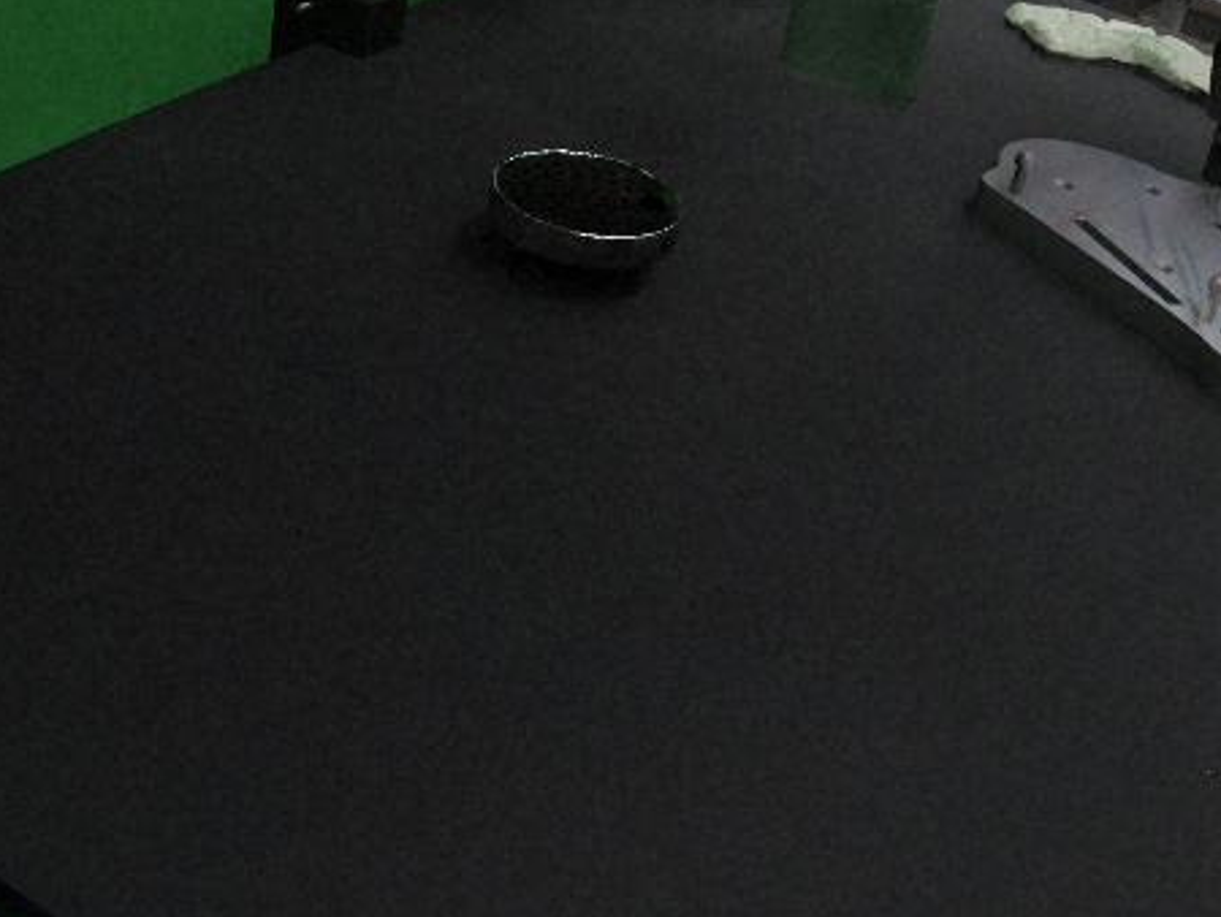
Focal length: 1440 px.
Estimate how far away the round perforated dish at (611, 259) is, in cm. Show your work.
True size ≈ 8.4 cm
Opposite edges: (488, 200), (675, 237)
Apparent size = √((675 - 488)² + (237 - 200)²) = 191 px
Depth = focal length · true size / apparent size = 1440 · 8.4 / 191 = 63.3 cm
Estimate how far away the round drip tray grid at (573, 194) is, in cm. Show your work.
True size ≈ 8.4 cm
Opposite edges: (498, 179), (677, 215)
Apparent size = √((677 - 498)² + (215 - 179)²) = 183 px
Depth = focal length · true size / apparent size = 1440 · 8.4 / 183 = 66.1 cm
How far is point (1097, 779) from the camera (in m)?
0.42
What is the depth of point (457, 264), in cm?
64.7
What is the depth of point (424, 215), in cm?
68.5
